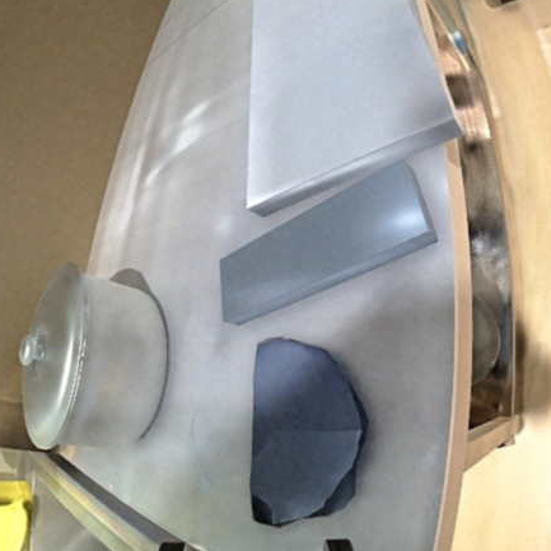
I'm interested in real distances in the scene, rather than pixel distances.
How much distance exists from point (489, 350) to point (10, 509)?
3.135ft

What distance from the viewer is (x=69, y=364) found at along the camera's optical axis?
0.911ft

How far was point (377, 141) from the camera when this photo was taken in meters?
0.232

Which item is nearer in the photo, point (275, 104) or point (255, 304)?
point (255, 304)

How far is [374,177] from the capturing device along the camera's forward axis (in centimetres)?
22.9

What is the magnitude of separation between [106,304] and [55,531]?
0.586 meters

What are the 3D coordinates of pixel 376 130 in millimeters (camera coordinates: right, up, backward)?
(63, 89, -235)

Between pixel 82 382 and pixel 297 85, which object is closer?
pixel 82 382

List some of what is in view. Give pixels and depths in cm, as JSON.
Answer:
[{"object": "metal pot", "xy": [113, 420], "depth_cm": 30.4}, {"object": "blue-grey whetstone", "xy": [364, 213], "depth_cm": 22.8}, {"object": "grey chopping board", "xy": [359, 34], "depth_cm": 26.7}, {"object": "blue rag", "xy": [326, 449], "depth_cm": 20.5}]

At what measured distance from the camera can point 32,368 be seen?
33.1cm

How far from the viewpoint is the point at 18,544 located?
1.689 feet

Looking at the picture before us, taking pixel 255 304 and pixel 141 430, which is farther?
pixel 141 430

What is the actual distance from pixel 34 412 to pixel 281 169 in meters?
0.295

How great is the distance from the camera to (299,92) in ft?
0.968

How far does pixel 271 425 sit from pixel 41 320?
24.7cm

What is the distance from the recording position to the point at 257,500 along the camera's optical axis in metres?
0.229

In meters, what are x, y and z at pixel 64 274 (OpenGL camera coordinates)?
(-0.196, 0.002, -0.342)

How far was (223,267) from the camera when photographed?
30.1 centimetres
